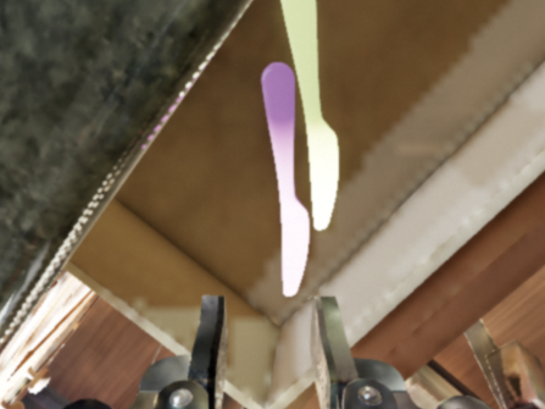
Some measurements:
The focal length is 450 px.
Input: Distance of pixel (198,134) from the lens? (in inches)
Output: roughly 12.7 inches
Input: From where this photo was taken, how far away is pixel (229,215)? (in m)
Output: roughly 0.340 meters
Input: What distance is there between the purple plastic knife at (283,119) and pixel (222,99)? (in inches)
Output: roughly 1.8 inches
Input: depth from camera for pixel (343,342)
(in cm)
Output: roughly 12.3 centimeters
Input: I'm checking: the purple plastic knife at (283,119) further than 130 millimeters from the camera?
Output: yes
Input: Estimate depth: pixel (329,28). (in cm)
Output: roughly 29.1 centimeters
